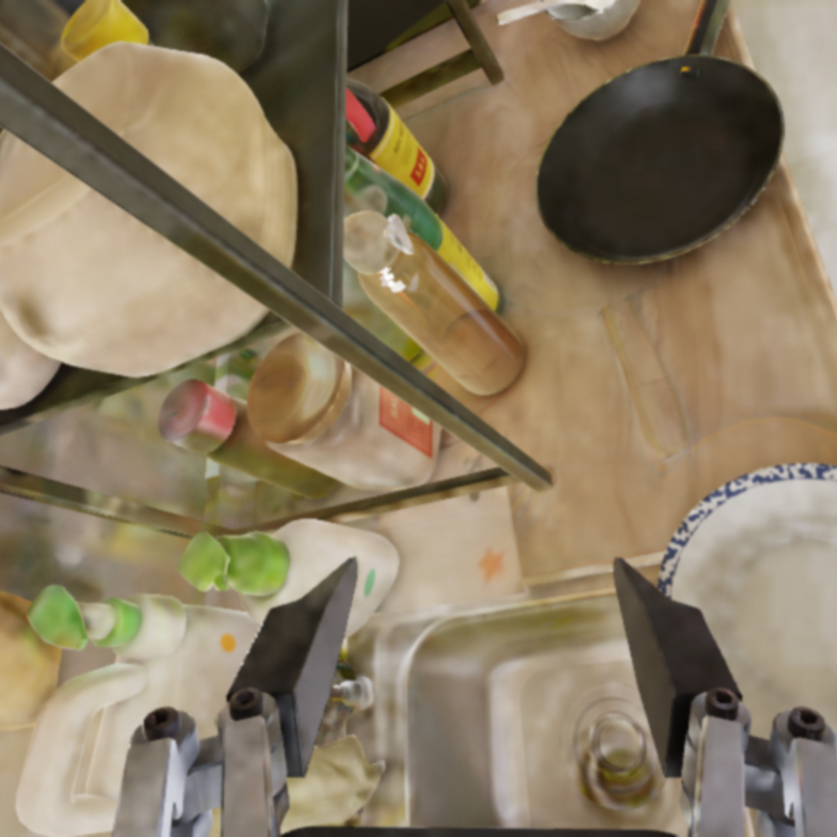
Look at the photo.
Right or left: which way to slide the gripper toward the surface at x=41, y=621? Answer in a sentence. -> The side of the gripper that the surface at x=41, y=621 is on is the left.
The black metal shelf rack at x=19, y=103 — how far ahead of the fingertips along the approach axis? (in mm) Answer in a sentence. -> Only counting the approach direction, the black metal shelf rack at x=19, y=103 is forward of the fingertip plane by 59 millimetres.
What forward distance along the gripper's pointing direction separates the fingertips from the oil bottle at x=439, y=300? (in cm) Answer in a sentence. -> Only counting the approach direction, the oil bottle at x=439, y=300 is forward of the fingertip plane by 35.4 centimetres.
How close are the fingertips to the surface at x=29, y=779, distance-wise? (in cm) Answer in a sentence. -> The separation between the fingertips and the surface at x=29, y=779 measures 40.7 centimetres.
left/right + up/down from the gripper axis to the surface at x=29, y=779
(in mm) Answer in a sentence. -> Aligning the claw with the surface at x=29, y=779 in the gripper's frame takes 280 millimetres to the left and 250 millimetres down.
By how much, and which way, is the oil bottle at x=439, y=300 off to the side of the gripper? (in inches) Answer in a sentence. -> The sideways correction needed to align the end effector with the oil bottle at x=439, y=300 is 1.4 inches to the left.
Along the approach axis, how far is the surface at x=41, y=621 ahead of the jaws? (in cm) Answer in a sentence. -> The gripper's remaining advance to be level with the surface at x=41, y=621 is 19.5 centimetres.
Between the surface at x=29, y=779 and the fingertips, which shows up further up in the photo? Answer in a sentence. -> The fingertips are further up in the photo.
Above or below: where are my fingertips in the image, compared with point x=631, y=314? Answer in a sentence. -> In the image, the fingertips are below point x=631, y=314.
